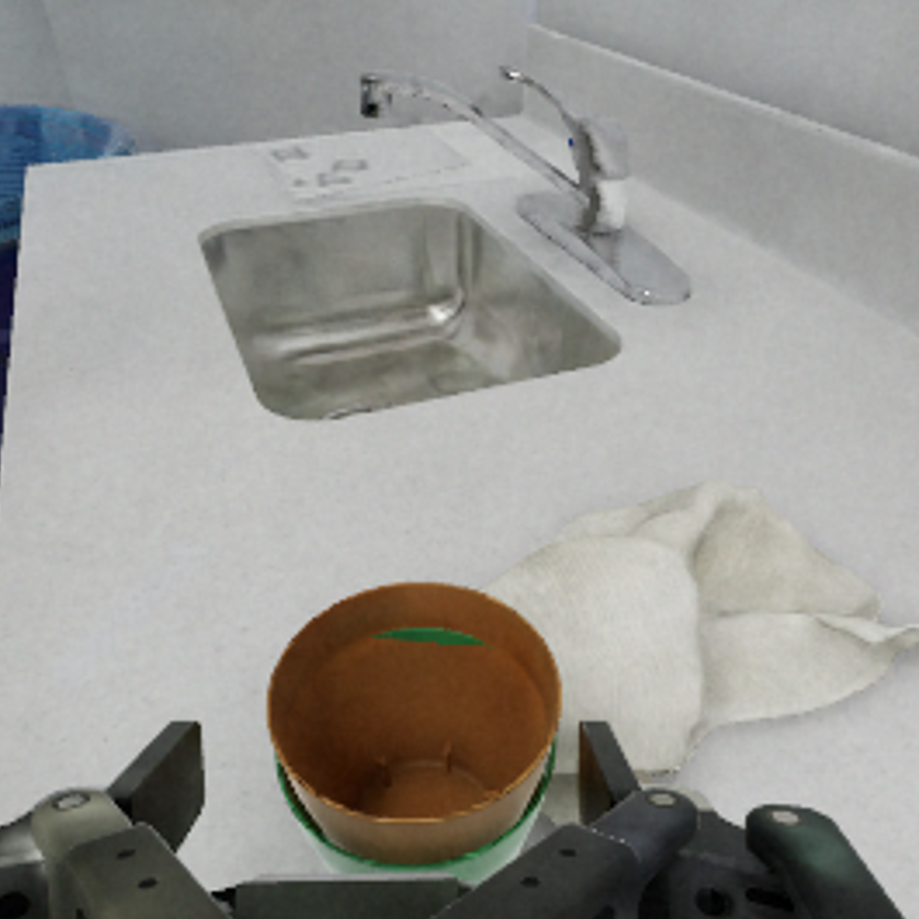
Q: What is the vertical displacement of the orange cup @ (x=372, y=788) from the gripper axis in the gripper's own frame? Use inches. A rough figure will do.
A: down 2 inches
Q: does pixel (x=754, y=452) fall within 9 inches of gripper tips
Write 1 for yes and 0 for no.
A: 0
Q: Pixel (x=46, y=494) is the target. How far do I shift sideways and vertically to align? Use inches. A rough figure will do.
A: left 8 inches; up 2 inches
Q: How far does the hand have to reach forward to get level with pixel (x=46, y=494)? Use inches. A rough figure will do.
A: 9 inches
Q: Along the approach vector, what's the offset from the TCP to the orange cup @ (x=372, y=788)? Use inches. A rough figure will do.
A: 3 inches
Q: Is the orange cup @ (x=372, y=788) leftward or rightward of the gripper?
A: left
